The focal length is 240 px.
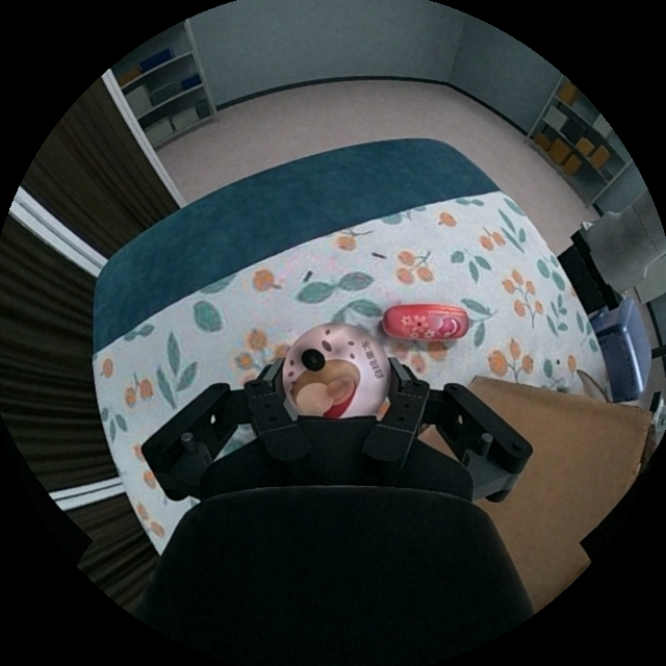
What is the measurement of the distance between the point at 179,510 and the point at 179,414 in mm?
204

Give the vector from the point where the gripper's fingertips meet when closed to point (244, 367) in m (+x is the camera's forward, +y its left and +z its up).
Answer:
(0.055, 0.085, -0.007)

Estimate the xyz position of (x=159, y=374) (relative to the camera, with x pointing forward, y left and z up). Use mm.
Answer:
(207, 186, -44)

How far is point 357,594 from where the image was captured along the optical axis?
13mm

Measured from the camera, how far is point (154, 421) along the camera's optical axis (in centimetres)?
19.2

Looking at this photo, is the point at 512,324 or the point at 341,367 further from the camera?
the point at 512,324

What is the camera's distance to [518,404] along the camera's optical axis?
14.0cm

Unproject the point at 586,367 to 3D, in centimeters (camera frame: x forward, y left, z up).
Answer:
(20.7, -37.6, -5.2)

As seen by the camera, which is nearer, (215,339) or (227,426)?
(227,426)

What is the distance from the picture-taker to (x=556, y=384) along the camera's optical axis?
0.666 ft

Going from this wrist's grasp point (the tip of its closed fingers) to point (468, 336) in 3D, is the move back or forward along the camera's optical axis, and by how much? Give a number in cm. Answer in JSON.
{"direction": "forward", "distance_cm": 6.4}

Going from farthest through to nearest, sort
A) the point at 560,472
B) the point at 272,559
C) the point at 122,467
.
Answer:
the point at 122,467, the point at 560,472, the point at 272,559

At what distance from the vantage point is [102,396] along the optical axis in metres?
0.196

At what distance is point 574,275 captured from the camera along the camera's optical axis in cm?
29.5

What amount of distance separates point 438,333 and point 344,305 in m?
0.091

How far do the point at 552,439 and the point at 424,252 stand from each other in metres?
0.222

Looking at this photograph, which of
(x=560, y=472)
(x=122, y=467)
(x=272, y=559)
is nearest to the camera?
(x=272, y=559)

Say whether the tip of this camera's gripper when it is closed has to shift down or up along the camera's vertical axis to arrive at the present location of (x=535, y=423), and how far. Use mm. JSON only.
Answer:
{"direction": "down", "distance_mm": 37}

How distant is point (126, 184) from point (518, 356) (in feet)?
3.000

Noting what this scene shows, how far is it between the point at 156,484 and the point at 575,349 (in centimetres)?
56.1

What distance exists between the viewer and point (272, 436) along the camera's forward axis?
0.063 m

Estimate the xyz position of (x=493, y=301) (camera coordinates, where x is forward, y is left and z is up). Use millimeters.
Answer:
(231, -185, 37)

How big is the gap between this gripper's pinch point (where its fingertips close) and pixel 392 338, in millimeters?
85

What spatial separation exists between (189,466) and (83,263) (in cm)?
55.6

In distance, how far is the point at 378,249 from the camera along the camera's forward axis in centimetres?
24.6

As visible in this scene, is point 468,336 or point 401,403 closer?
point 401,403

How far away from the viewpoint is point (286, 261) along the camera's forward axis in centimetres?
24.1
